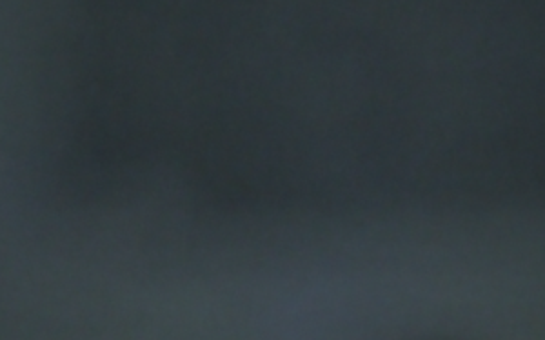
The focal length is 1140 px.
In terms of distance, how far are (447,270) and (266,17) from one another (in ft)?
0.16

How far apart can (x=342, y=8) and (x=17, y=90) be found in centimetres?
4.8

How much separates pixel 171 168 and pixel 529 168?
0.05 metres

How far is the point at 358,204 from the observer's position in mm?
171

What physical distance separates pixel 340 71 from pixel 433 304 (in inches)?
1.67

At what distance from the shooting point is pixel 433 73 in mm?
161

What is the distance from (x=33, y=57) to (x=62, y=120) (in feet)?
0.03

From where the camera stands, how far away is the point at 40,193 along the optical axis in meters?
0.17

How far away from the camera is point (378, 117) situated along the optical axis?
0.16 meters

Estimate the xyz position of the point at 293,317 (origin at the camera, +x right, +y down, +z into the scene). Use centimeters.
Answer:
(0.3, 2.3, 18.2)

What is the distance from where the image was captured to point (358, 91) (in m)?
0.16

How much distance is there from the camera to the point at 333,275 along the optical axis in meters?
0.18

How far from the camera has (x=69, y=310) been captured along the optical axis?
0.18 m

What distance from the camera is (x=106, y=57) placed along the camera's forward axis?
6.39 inches

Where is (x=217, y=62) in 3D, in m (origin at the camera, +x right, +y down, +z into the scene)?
(-0.008, -0.015, 0.162)

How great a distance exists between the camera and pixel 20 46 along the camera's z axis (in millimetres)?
162

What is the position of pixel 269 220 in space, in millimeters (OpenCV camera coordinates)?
(0, 8, 174)
